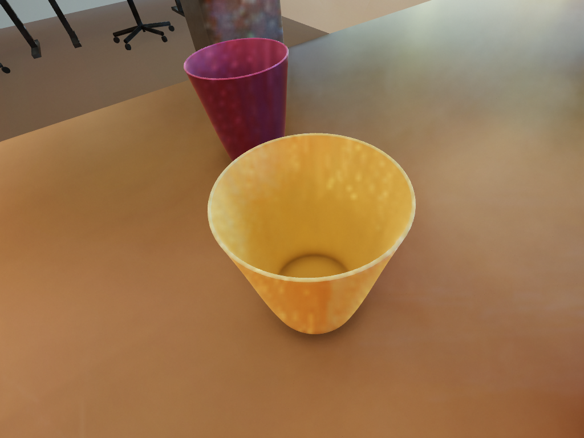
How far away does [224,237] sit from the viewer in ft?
0.360

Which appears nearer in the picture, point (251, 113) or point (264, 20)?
point (251, 113)

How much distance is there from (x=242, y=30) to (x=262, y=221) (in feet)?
1.496

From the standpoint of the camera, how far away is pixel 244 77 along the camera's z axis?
0.181 m

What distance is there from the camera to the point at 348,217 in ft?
0.504

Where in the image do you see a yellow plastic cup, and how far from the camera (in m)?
[329,230], 0.168 m

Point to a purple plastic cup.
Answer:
[251,120]

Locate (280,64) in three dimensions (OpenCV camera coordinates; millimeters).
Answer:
(-8, -106, 191)

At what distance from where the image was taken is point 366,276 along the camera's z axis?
90 millimetres

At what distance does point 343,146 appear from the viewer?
13.0 cm

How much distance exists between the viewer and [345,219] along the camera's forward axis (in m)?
0.156

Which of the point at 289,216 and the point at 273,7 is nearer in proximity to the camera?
the point at 289,216

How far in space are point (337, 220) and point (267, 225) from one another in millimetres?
40

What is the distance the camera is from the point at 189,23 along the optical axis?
20.26 inches

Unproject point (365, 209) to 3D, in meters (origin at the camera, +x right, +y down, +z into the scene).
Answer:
(0.037, -0.005, 0.140)

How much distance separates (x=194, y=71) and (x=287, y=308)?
7.77 inches

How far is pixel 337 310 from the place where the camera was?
11.4 cm

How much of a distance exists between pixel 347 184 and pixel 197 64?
167 millimetres

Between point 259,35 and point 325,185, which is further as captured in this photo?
point 259,35
